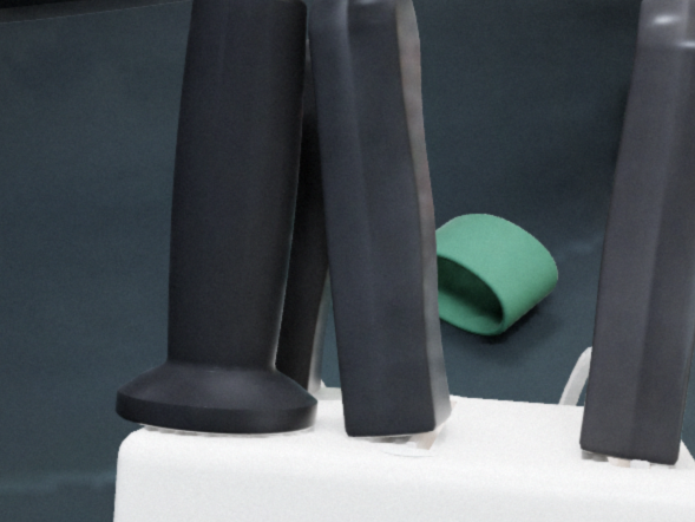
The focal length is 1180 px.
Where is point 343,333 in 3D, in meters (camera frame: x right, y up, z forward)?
(0.000, -0.009, 0.140)

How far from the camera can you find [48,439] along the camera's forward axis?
1.094 feet

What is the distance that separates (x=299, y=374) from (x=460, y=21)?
1.335 ft

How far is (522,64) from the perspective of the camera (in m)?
0.514

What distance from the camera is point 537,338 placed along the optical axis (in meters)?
0.360

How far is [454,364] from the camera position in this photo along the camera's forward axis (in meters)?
0.352

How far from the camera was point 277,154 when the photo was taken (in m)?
0.143

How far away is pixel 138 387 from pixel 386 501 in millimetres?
33

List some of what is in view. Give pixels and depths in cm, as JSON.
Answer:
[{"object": "toy sharpening steel", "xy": [212, 145], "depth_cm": 14.1}, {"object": "toy kitchen knife", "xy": [368, 158], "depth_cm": 13.9}]

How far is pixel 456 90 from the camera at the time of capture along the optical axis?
1.628 ft

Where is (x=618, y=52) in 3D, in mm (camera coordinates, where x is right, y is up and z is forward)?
(121, 93, 520)

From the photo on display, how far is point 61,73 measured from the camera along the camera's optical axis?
525mm

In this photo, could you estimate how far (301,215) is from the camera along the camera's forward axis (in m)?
0.175

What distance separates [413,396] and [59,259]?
289 millimetres

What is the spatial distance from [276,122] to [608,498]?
5.8cm
